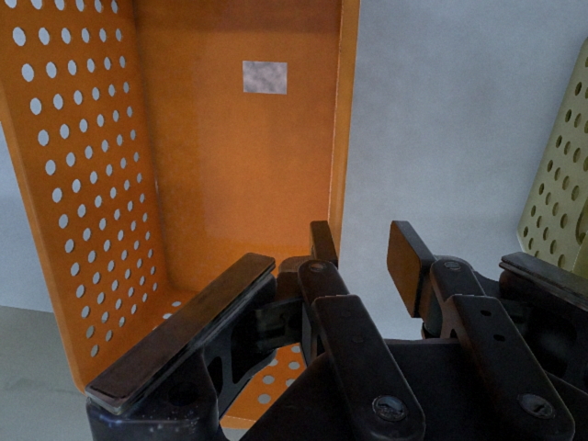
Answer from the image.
Prompt: From this vantage point, how far off is the spot at pixel [56, 62]? I need it in metres. Answer in a sentence.
Response: In this image, the depth of the spot at pixel [56, 62] is roughly 0.220 meters.

Prompt: distance camera the spot at pixel [89, 404]
I need it in metres. Answer in a sentence.
Response: The distance from the camera to the spot at pixel [89, 404] is 0.075 meters.

Prompt: Which is farther out, the spot at pixel [541, 401] or the spot at pixel [327, 11]? Answer in a sentence.
Response: Of the spot at pixel [541, 401] and the spot at pixel [327, 11], the one with the larger depth is the spot at pixel [327, 11].

